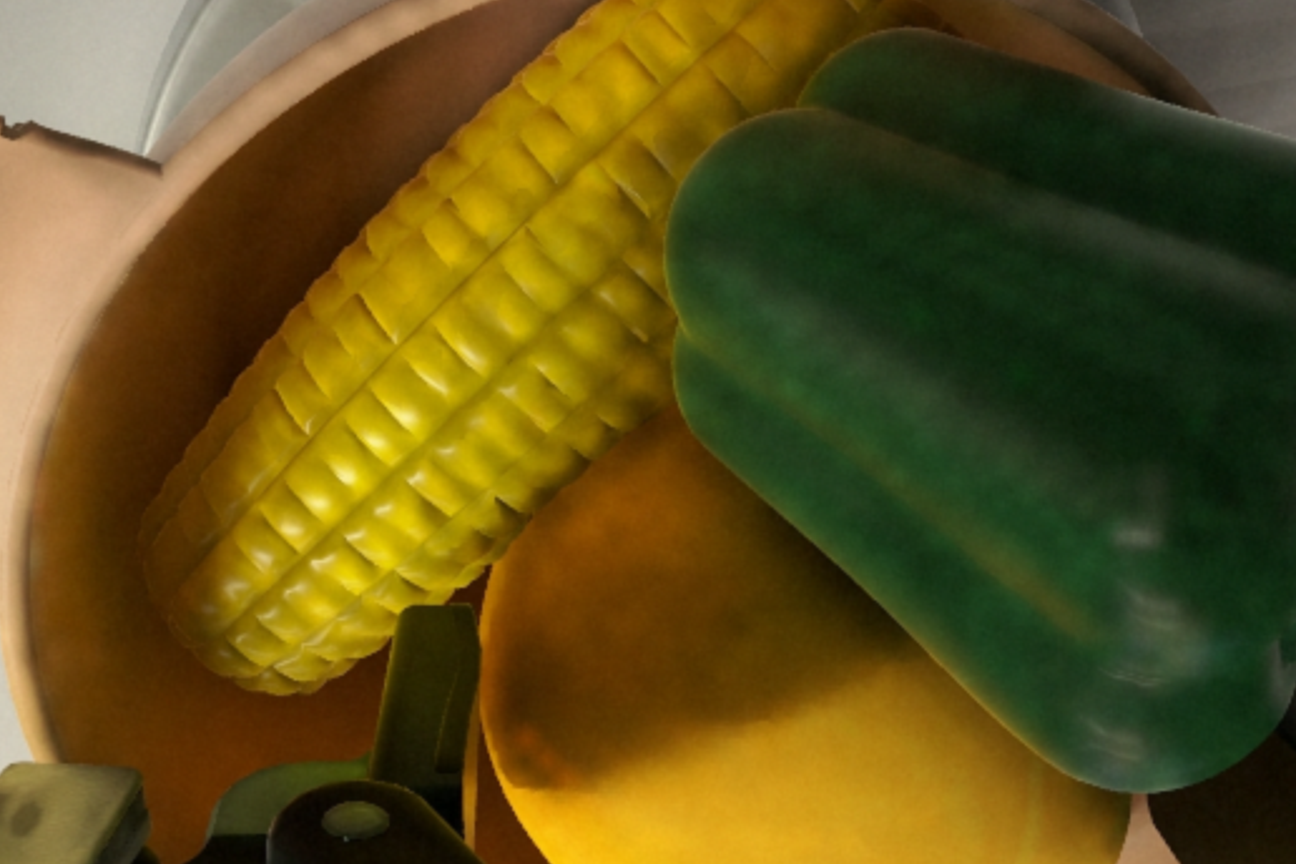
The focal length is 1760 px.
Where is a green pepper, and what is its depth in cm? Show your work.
Pixel: (945, 305)
Opposite edges: (1009, 730), (1195, 110)
Size in pixels = sqrt((1195 - 1009)^2 + (730 - 110)^2) = 647 px
True size: about 4.8 cm
Distance = focal length * true size / size in pixels = 1760 * 4.8 / 647 = 13.1 cm
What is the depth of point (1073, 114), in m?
0.133
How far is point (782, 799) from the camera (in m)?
0.149
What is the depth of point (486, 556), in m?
0.172
